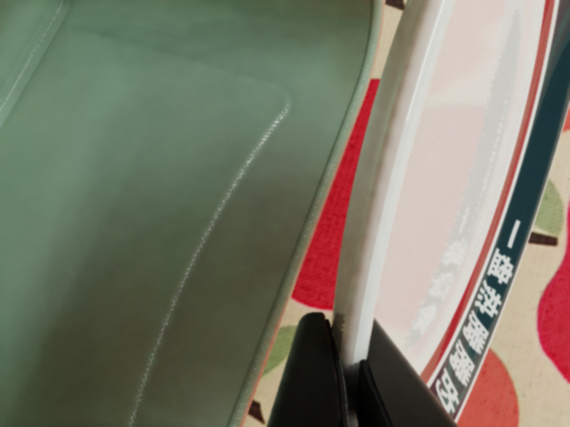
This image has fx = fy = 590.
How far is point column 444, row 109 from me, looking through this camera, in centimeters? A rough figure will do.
13 cm
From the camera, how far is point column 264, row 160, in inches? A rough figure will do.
12 in
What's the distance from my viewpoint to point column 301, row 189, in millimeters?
296 mm
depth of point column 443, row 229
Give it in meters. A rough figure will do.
0.16 m
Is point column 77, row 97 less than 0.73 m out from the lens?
yep
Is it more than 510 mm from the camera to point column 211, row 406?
nope
